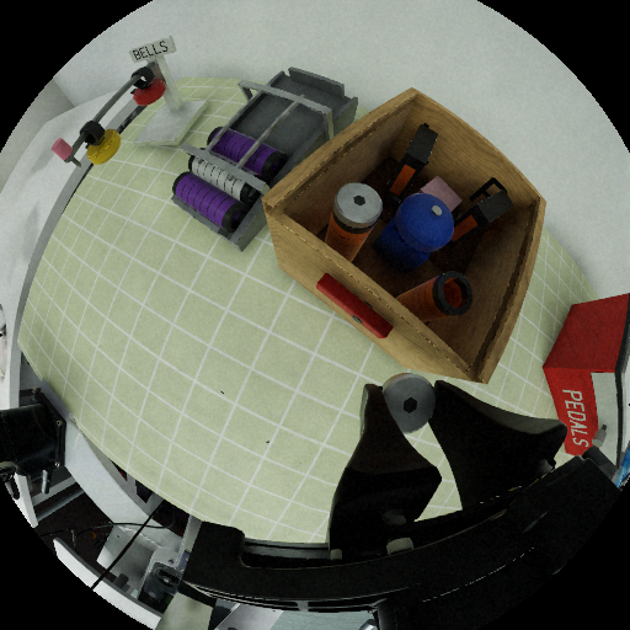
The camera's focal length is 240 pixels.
What's the straight-line gap from fingertip to the rack seen at column 300, row 107 (cm)? Answer in JSON.
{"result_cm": 28.3}
Camera distance of the black orange block seen at column 462, row 231 (cm)? Answer in JSON.
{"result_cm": 17.9}
sideways offset the black orange block seen at column 462, row 231 vs gripper
I need it in cm. Answer in JSON. Count left as positive.
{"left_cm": -8.4}
How far are the fingers' ends from the orange ribbed cylinder seen at column 457, row 291 (cm)? Answer in JSON.
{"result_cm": 9.0}
gap between jaw tips and the bell stand seen at column 186, row 115 (cm)? Answer in JSON.
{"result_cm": 43.1}
Am I supposed to move up or down in my camera frame to point at the black orange block seen at column 462, row 231? Answer in JSON.
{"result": "up"}
